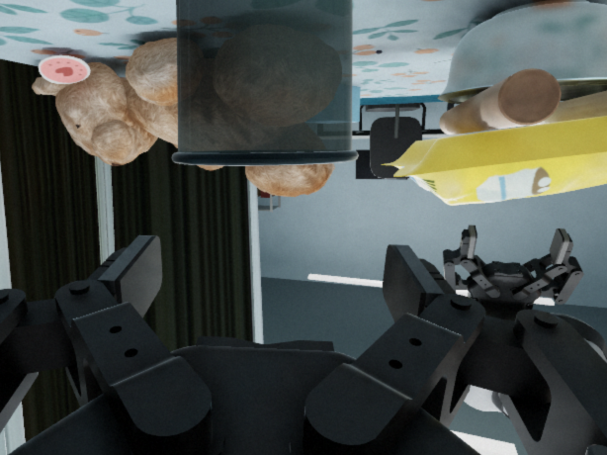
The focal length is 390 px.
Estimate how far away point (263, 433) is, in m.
0.066
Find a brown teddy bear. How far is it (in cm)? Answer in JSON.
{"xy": [87, 103], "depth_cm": 42.3}
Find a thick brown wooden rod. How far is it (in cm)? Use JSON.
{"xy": [525, 103], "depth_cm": 19.4}
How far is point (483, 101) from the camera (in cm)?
22.8
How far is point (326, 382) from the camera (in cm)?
6.6
